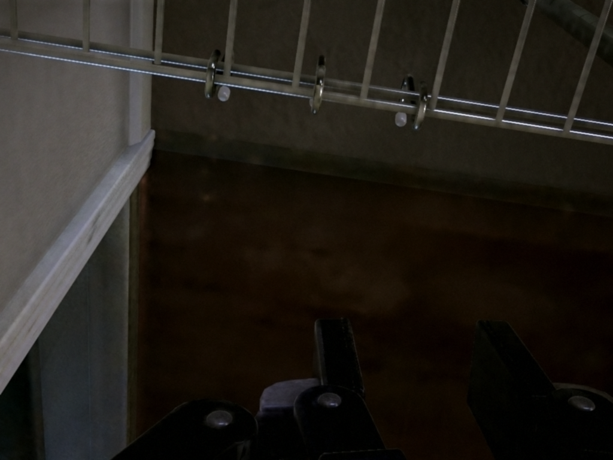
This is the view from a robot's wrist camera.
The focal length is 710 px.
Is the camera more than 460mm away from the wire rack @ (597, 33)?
Nope.
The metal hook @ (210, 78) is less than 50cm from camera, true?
Yep.
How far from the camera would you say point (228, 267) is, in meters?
Approximately 1.037m.
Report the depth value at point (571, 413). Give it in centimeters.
Approximately 11.7cm.
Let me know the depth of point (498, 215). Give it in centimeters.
Approximately 98.0cm.
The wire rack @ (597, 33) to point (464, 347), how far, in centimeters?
Approximately 84.1cm.
